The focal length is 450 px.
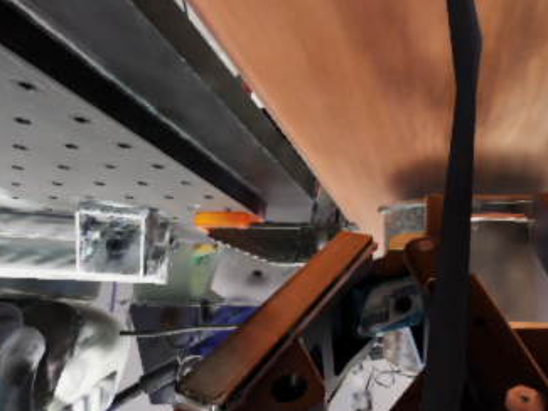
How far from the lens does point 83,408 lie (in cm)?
41.0

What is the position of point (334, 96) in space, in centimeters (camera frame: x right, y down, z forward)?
(2.1, -3.6, 14.2)

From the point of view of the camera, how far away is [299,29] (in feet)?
0.369

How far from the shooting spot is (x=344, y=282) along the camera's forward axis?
0.359ft

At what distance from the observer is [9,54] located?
16.6 cm

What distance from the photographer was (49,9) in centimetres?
15.9

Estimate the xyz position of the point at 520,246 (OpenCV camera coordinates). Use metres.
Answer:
(0.095, 0.017, 0.155)

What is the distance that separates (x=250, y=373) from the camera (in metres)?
0.085

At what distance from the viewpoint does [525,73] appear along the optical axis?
10.9cm

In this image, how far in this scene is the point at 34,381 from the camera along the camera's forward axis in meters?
0.388

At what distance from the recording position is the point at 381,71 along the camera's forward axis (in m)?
0.123

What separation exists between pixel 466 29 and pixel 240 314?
65.90 inches

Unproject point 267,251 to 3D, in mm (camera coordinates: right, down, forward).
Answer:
(3, 28, 319)
